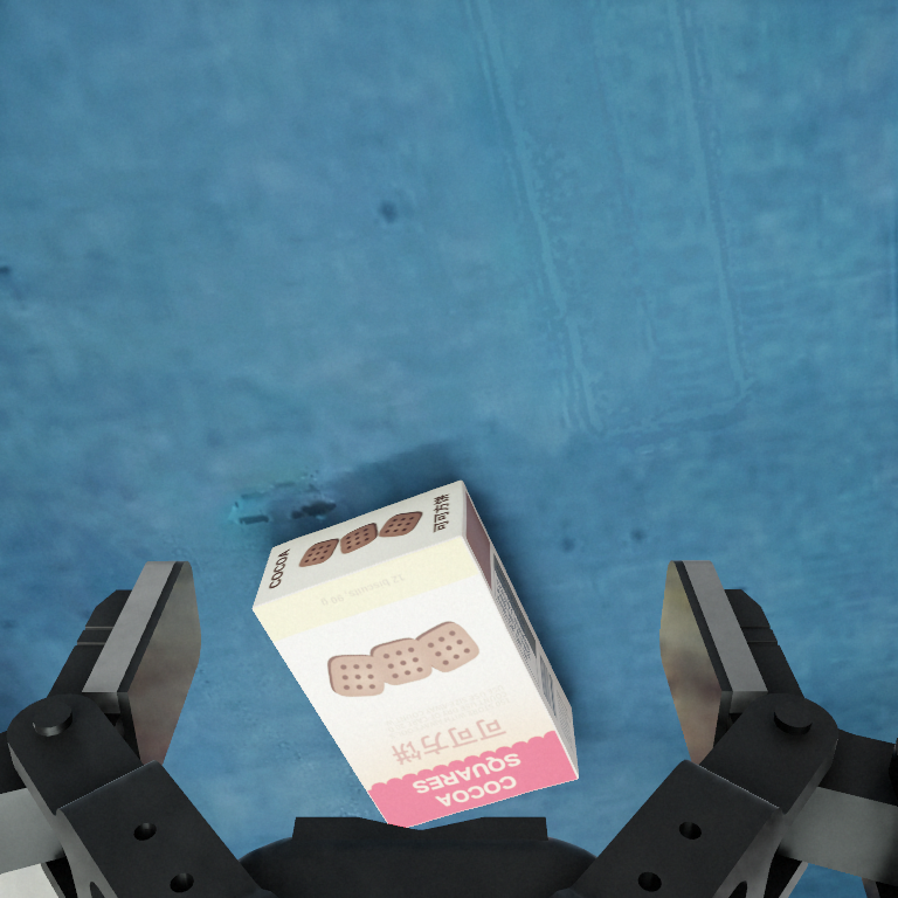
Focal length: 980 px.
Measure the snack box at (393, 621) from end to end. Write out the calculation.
True span ~ 15.6 cm
Edge pixels: (346, 521), (482, 805)
Apparent span = sqrt((482 - 346)**2 + (805 - 521)**2) = 315 px
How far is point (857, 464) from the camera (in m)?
0.443
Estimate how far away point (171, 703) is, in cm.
16.2
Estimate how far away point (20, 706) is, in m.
0.521
